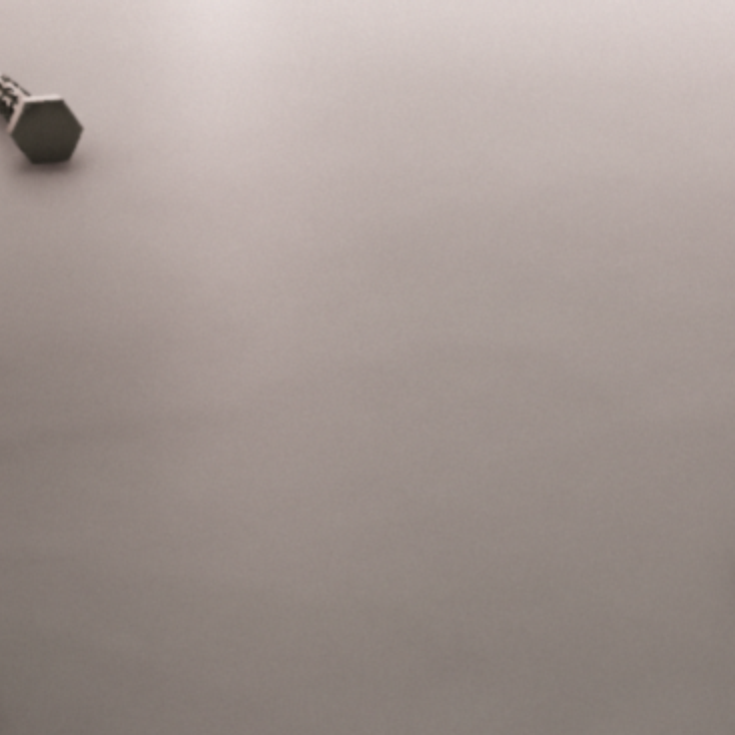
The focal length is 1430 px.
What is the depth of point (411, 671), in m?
0.190
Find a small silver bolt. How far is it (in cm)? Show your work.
Position in the image: (49, 127)
Endpoints: (8, 132), (57, 95)
Size in pixels = √((57 − 8)² + (132 − 95)²) = 61 px
Physical size ≈ 1.6 cm
Distance = focal length × physical size ÷ size in pixels = 1430 × 1.6 ÷ 61 = 37.5 cm
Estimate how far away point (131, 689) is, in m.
0.184
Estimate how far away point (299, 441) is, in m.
0.246
